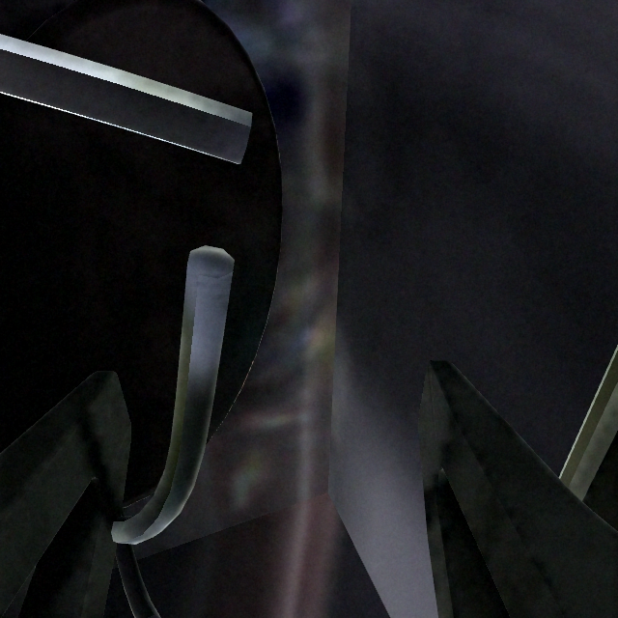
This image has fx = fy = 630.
[INFO] d(the surface at (476, 426), the surface at (185, 16)): 8 cm.
[INFO] the surface at (476, 426) compared to the surface at (185, 16), nearer: The surface at (476, 426).
[INFO] 3D dist the surface at (101, 560) to the surface at (552, 319): 8 cm.
[INFO] distance from camera to the surface at (552, 319): 10 cm.
[INFO] depth at the surface at (101, 560): 9 cm.
[INFO] closest between the surface at (201, 589) and the surface at (396, 21): The surface at (396, 21).
